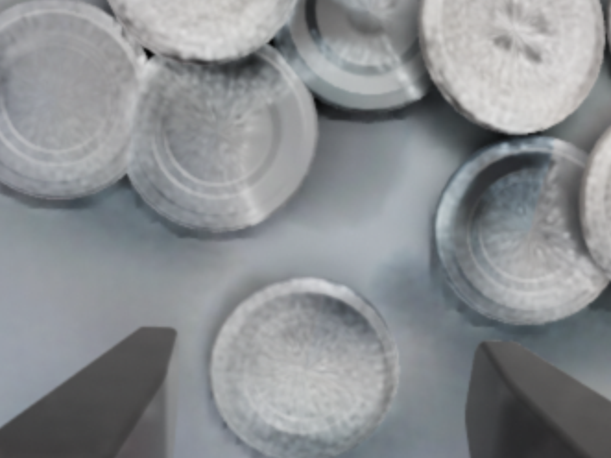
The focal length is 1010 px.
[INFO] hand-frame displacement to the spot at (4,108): 0.039 meters to the left, 0.022 meters up, 0.029 meters forward
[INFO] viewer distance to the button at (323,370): 0.133 meters
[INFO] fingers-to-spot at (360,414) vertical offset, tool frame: 0.015 meters down
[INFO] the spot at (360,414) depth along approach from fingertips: 0.015 meters
